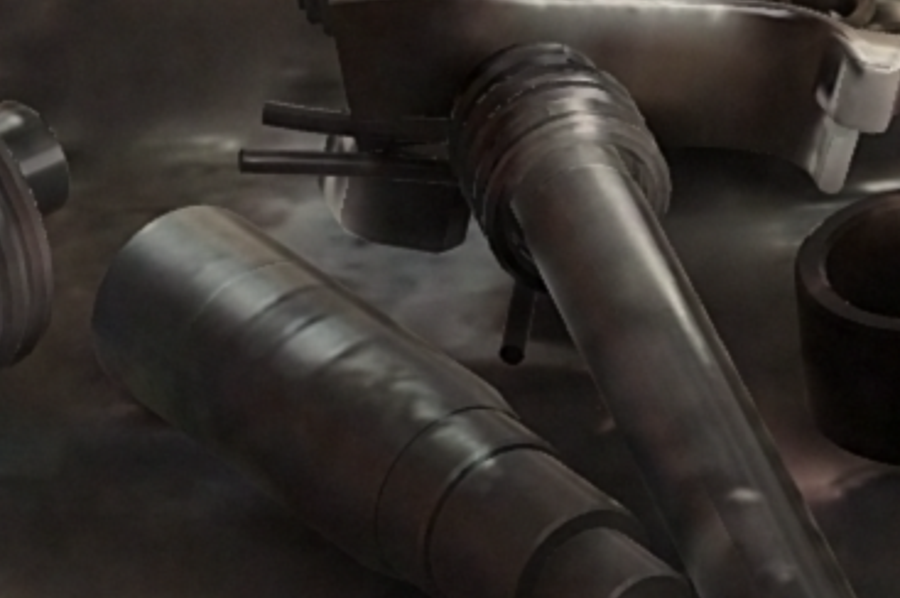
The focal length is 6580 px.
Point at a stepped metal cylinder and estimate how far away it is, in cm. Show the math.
Position in the image: (425, 498)
Opposite edges: (334, 543), (461, 365)
Apparent span = √((461 - 334)² + (543 - 365)²) = 219 px
Physical span ≈ 2.4 cm
Depth = focal length × physical span / apparent span = 6580 × 2.4 / 219 = 72.1 cm
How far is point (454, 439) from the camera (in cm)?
72.1
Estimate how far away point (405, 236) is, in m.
0.791
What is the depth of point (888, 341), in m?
0.743
